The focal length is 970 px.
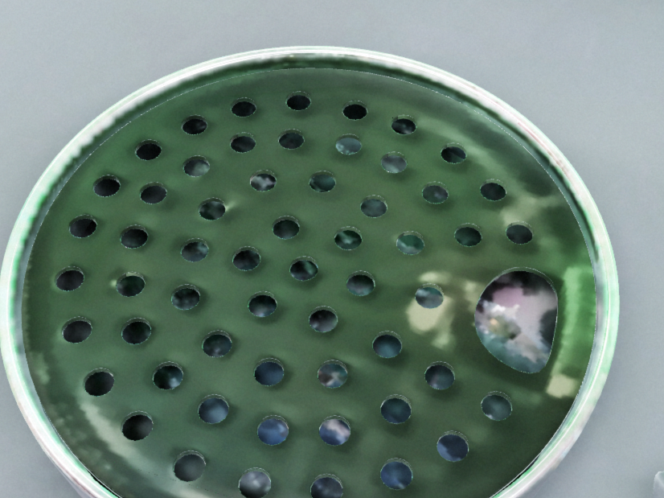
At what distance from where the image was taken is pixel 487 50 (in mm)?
219

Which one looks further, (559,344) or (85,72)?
(85,72)

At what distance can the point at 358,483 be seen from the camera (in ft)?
0.407

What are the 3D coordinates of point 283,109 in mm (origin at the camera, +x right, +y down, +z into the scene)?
(-8, -23, 162)

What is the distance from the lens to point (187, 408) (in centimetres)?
13.0

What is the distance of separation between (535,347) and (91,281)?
0.068 m

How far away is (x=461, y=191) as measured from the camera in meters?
0.152

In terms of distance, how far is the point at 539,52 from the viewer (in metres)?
0.219

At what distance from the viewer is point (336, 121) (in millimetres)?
160

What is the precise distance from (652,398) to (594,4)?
10.2 centimetres

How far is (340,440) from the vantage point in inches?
5.56

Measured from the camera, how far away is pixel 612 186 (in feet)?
0.644

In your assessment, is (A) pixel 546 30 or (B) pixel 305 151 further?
(A) pixel 546 30

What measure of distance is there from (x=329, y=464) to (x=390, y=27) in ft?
0.413

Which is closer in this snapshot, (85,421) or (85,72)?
(85,421)

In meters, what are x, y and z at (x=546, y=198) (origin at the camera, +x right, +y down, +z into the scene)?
(0.033, -0.008, 0.151)

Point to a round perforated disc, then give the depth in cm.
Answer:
(358,256), 14.5 cm

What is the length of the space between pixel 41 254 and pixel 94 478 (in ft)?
0.111
